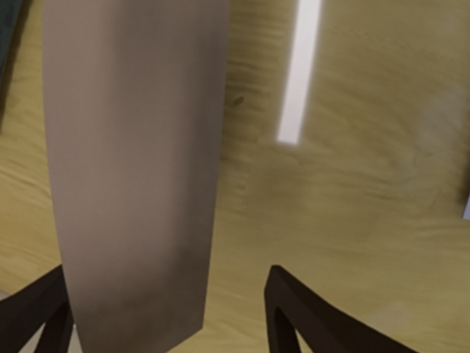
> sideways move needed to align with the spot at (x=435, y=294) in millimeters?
215 millimeters right
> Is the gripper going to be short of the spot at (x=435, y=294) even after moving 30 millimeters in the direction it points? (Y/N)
Y
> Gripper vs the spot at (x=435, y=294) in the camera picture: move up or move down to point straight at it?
down
